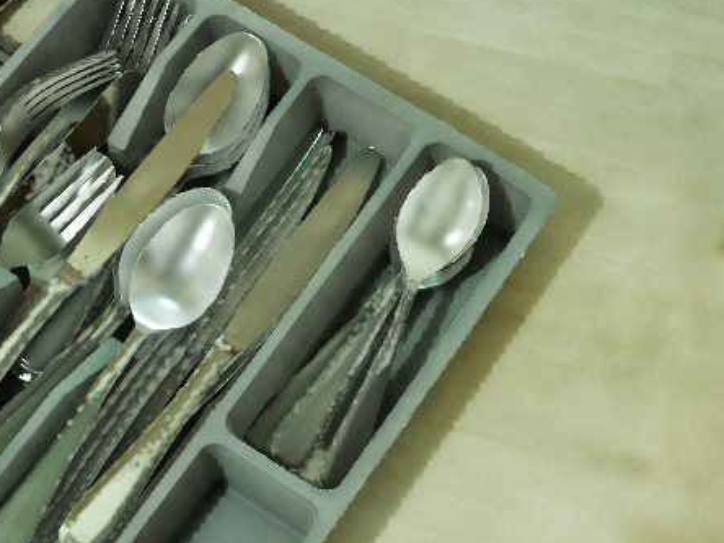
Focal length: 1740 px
**Question:** Is the spoon seen at (193, 250) nearer than 200 centimetres to the camera or not? True or false?
**Answer:** True

**Question:** What's the range from the camera to the teaspoon seen at (450, 203)?
**Answer:** The teaspoon seen at (450, 203) sits 81.0 centimetres from the camera.

**Question:** Camera-to-knife seen at (116, 224) range?
**Answer:** The depth of the knife seen at (116, 224) is 81.9 centimetres.

**Question:** At what distance from the camera does pixel (64, 209) appear?
**Answer:** From the lens, pixel (64, 209) is about 84.5 centimetres away.

**Question:** Distance of pixel (408, 183) from camera < 200 centimetres? True or false?
**Answer:** True

